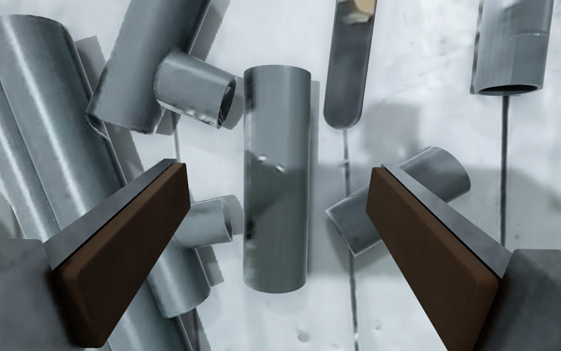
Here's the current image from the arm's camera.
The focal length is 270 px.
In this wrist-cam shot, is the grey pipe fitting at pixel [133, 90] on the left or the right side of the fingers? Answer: Left, that's it.
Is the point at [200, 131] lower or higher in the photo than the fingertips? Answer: The point at [200, 131] is higher in the photo.
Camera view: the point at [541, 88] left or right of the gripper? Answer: Right, I think.
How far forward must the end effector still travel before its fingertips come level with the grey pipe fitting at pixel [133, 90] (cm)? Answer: Roughly 5.2 cm ahead of the tips.
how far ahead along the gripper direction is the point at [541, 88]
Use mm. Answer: 61 mm in the pointing direction.
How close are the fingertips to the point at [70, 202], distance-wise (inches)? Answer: 4.1 in from the fingertips.
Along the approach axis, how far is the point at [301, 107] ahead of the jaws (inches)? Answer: Roughly 2.0 in.
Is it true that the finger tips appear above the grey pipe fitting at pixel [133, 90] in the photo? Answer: No.
